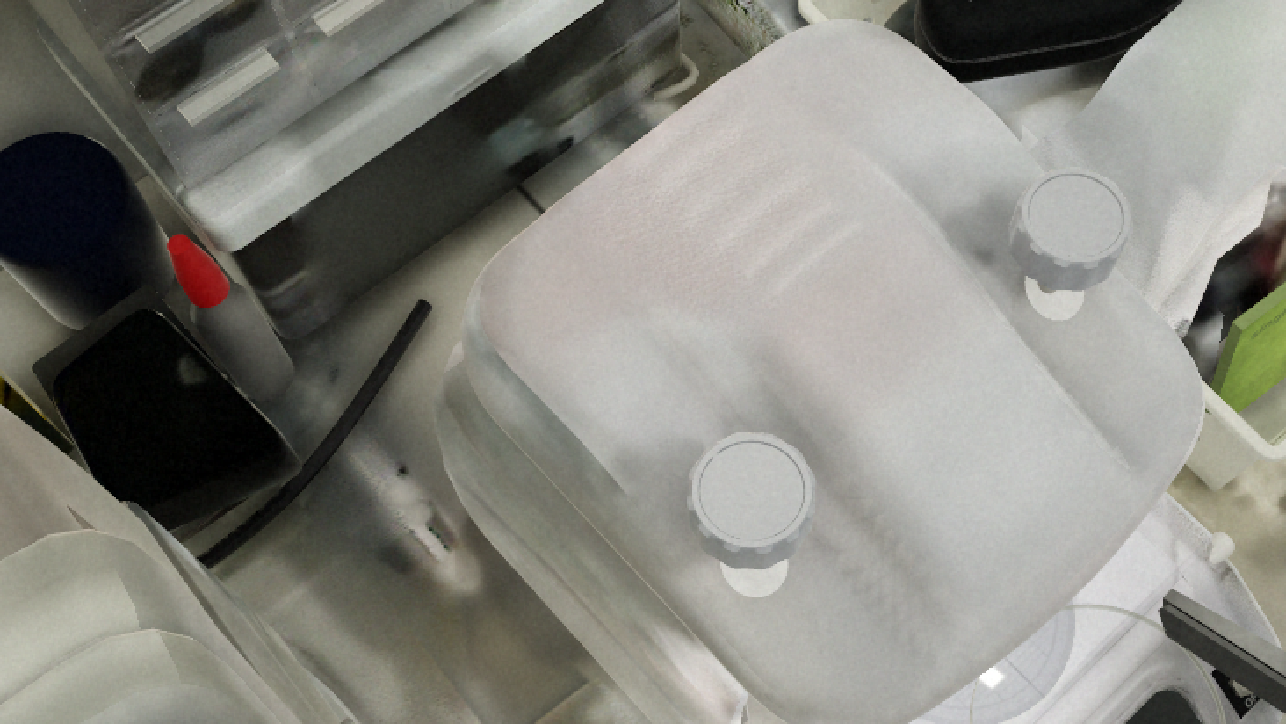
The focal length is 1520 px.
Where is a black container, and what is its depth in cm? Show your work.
Location: (178, 470)
Endpoints: (83, 351), (234, 502)
Apparent span = √((234 − 83)² + (502 − 351)²) = 214 px
True span ≈ 7.7 cm
Depth = focal length × true span ÷ apparent span = 1520 × 7.7 ÷ 214 = 54.7 cm
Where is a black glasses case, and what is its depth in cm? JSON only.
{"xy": [984, 50], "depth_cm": 59.4}
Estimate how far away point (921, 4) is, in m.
0.598
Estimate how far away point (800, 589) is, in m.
0.386
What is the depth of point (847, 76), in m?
0.419
